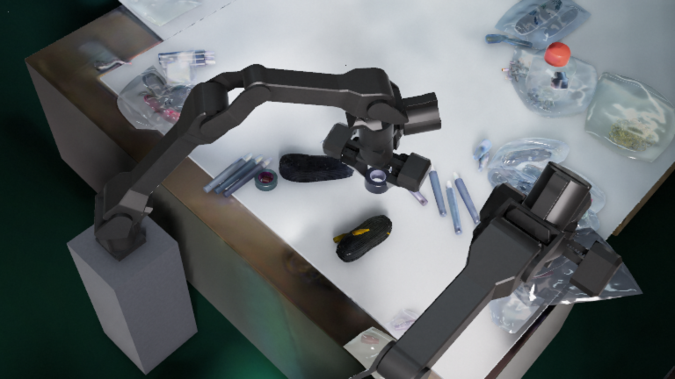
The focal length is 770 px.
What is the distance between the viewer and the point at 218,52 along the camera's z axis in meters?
1.705

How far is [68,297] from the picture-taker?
66.72 inches

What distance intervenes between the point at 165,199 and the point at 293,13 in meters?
0.570

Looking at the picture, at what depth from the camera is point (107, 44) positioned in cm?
171.8

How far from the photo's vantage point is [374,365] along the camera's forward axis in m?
0.784

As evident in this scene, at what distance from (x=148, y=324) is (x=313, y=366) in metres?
0.330

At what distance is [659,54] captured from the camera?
5.747 ft

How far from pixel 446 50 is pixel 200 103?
77.6cm

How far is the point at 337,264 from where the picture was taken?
1367mm

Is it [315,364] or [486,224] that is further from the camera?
[315,364]

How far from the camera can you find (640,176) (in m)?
1.521

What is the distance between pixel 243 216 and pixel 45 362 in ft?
1.828

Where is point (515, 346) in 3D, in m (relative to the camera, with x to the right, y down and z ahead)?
(0.299, 0.263, 1.287)

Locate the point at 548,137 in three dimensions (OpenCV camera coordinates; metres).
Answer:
(0.435, -0.108, 1.579)

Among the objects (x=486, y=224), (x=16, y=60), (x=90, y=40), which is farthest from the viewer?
(x=16, y=60)

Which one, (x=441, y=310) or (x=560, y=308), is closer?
(x=441, y=310)

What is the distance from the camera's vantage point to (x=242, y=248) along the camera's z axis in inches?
54.69
